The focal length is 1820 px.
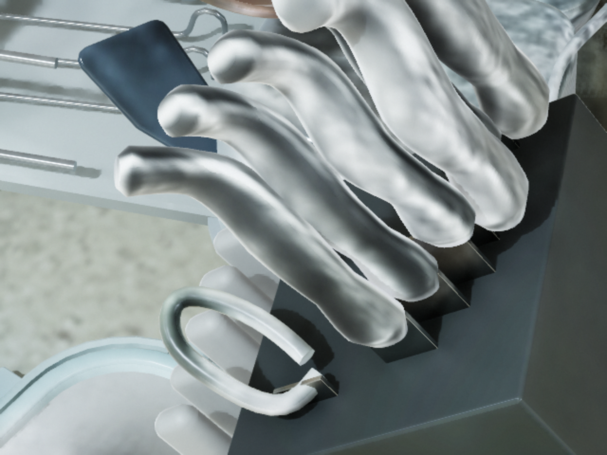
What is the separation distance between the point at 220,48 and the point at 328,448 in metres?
0.136

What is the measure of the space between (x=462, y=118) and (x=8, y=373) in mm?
329

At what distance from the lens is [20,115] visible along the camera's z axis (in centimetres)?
90.1

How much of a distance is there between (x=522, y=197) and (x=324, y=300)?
2.72 inches

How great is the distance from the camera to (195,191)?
1.747 feet

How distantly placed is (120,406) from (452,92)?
0.308 metres

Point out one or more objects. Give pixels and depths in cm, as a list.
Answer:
- knife (411,106): 51.5 cm
- scissors (308,393): 57.7 cm

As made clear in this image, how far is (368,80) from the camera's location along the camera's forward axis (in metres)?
0.516

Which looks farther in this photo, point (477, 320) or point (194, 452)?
point (194, 452)

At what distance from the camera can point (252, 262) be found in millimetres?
679

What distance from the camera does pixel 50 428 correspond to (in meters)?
0.776

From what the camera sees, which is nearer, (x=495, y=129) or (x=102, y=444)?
(x=495, y=129)

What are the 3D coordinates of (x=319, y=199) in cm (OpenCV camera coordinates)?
(0.5, -0.8, 52.9)

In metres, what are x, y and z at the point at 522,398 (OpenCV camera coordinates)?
(0.063, 0.049, 0.523)

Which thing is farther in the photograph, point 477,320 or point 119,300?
point 119,300

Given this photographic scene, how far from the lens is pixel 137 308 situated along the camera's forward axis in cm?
82.1

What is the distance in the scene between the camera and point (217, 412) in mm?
644

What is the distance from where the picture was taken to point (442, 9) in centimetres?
53.9
